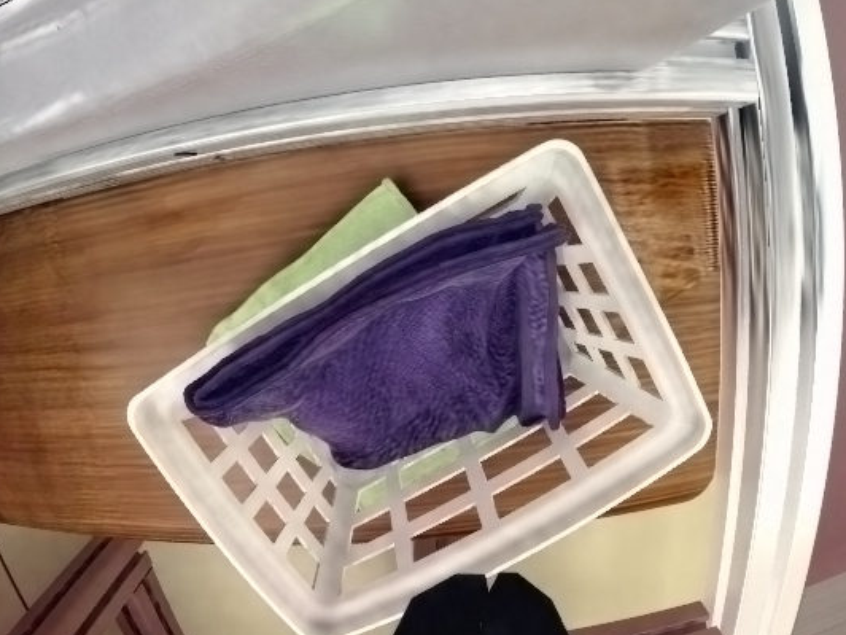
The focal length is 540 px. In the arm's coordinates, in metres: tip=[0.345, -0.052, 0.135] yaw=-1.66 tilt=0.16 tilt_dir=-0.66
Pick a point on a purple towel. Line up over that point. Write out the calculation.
Purple towel: pixel (433, 319)
Going straight down, the gripper lands at: (456, 383)
Offset right in the picture ≈ -0.007 m
Offset up in the picture ≈ 0.025 m
Picture right, in the arm's axes = (cos(yaw), sin(yaw)) = (cos(-1.66), sin(-1.66)) = (-0.089, -0.996)
Picture up, in the arm's axes = (-sin(yaw), cos(yaw)) = (0.996, -0.089)
Move = offset right × picture right + offset up × picture up = -0.007 × (-0.089, -0.996) + 0.025 × (0.996, -0.089) = (0.026, 0.005) m
New position = tip + move = (0.345, -0.052) + (0.026, 0.005) = (0.371, -0.047) m
Length of the move = √(0.026² + 0.005²) = 0.026 m
Lined up before moving (within 0.02 m)? 0.026 ≥ 0.02, so no
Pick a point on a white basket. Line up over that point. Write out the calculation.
White basket: pixel (517, 532)
Going straight down, the gripper lands at: (456, 383)
Offset right in the picture ≈ 0.016 m
Offset up in the picture ≈ -0.035 m
Picture right, in the arm's axes = (cos(yaw), sin(yaw)) = (cos(-1.66), sin(-1.66)) = (-0.089, -0.996)
Picture up, in the arm's axes = (-sin(yaw), cos(yaw)) = (0.996, -0.089)
Move = offset right × picture right + offset up × picture up = 0.016 × (-0.089, -0.996) + (-0.035) × (0.996, -0.089) = (-0.036, -0.013) m
New position = tip + move = (0.345, -0.052) + (-0.036, -0.013) = (0.309, -0.065) m
Length of the move = √((-0.036)² + (-0.013)²) = 0.038 m
Lined up before moving (within 0.02 m)? 0.038 ≥ 0.02, so no
